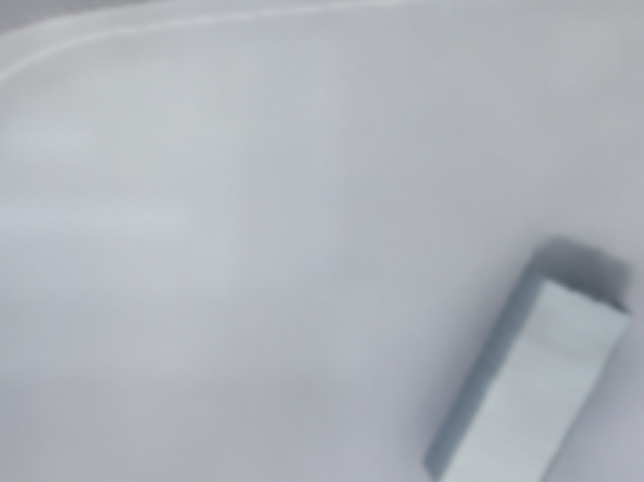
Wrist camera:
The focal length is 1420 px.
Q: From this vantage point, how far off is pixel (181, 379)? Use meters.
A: Around 0.175 m.
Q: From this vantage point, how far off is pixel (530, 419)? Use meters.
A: Around 0.178 m.
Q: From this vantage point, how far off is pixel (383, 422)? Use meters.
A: Around 0.182 m.
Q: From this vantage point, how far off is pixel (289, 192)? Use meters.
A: Around 0.171 m.
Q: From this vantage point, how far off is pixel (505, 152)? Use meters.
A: Around 0.174 m.
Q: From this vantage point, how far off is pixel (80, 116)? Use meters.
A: Around 0.163 m.
